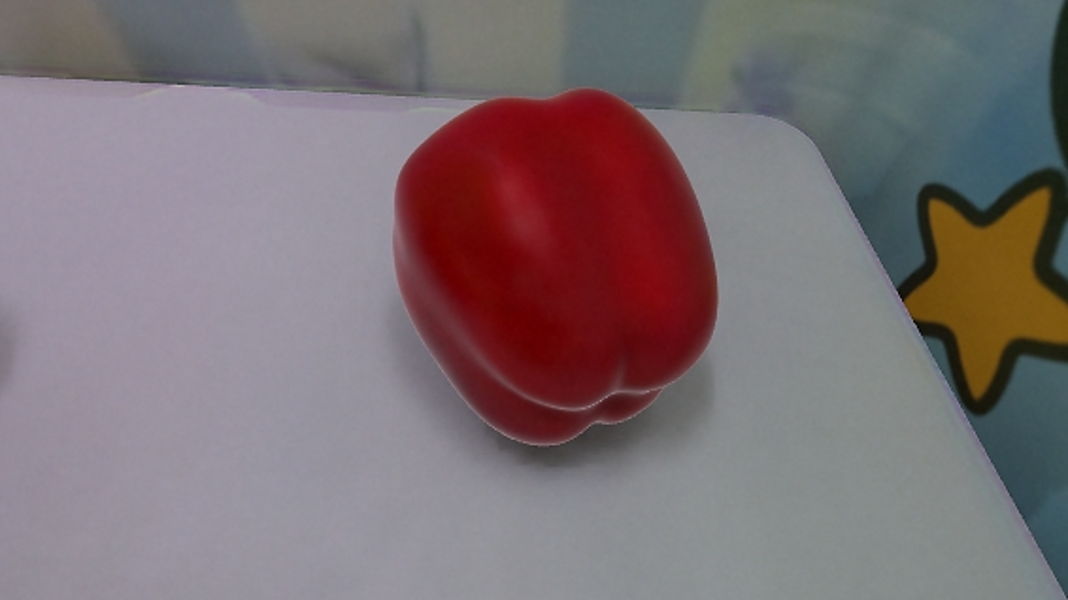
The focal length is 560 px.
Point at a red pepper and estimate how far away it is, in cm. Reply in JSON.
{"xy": [561, 246], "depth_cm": 11.4}
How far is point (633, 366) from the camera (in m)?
0.123
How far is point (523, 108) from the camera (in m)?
0.126
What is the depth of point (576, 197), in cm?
11.9
